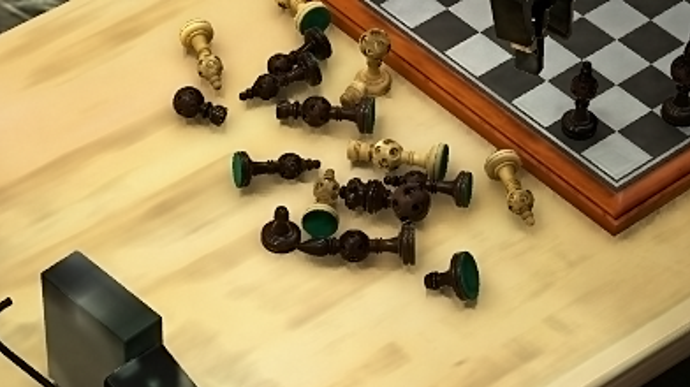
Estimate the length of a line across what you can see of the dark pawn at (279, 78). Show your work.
Physical size: about 6.6 cm
Edge pixels: (241, 92), (318, 66)
Apparent size = sqrt((318 - 241)^2 + (92 - 66)^2) = 81 px
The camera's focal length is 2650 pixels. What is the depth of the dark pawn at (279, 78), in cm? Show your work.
Distance = focal length * physical size / apparent size = 2650 * 6.6 / 81 = 215.9 cm
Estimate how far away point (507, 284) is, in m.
2.019
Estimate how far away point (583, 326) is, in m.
1.988
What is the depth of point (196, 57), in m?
2.204
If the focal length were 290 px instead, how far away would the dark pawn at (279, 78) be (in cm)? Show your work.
Distance = focal length * physical size / apparent size = 290 * 6.6 / 81 = 23.6 cm
